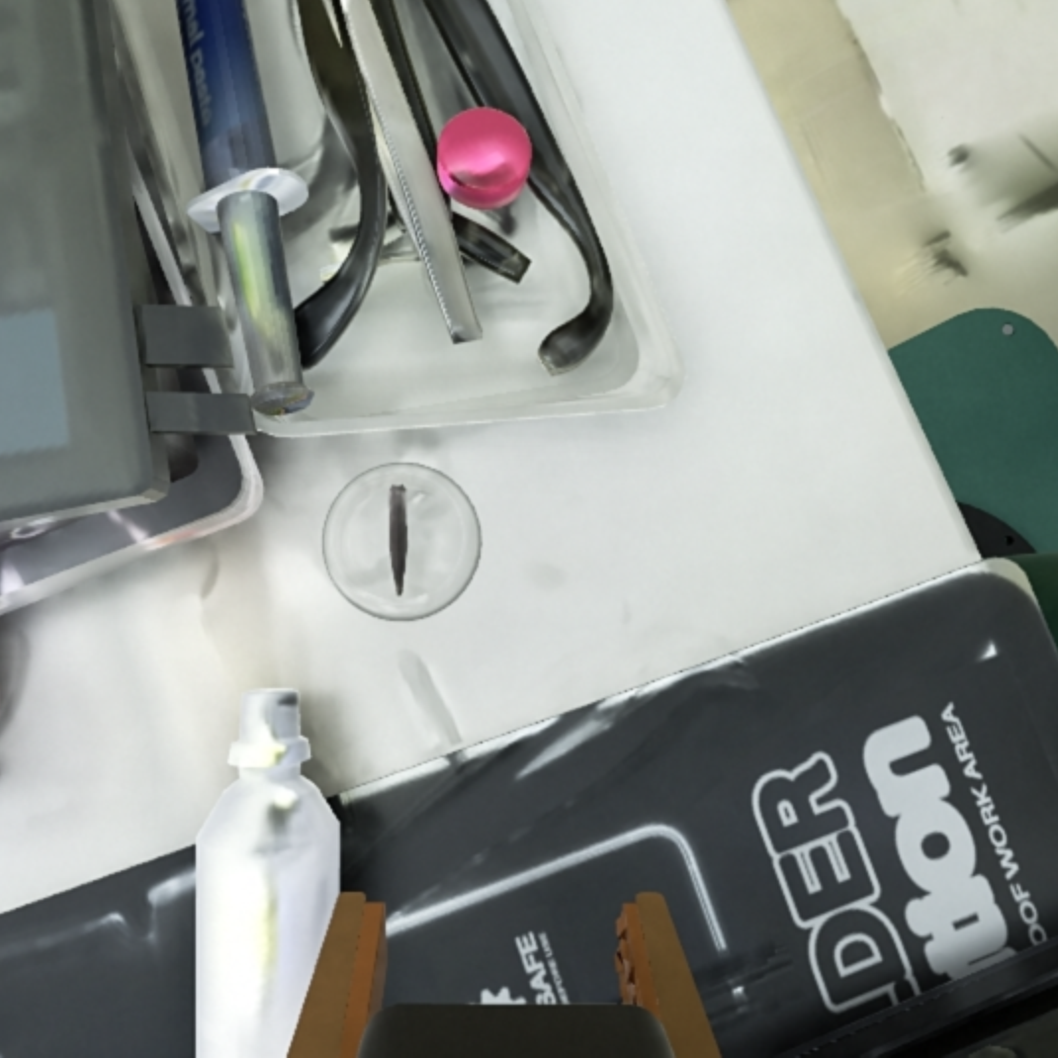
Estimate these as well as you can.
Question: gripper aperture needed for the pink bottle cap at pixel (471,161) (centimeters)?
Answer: 2.2 cm

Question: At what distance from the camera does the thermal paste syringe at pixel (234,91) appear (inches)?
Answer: 8.0 in

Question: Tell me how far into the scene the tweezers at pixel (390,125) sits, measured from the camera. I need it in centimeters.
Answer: 20.6 cm

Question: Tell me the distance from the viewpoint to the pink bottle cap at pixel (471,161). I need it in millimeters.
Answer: 206 mm

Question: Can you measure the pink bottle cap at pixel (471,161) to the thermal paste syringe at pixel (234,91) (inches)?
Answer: 2.2 in

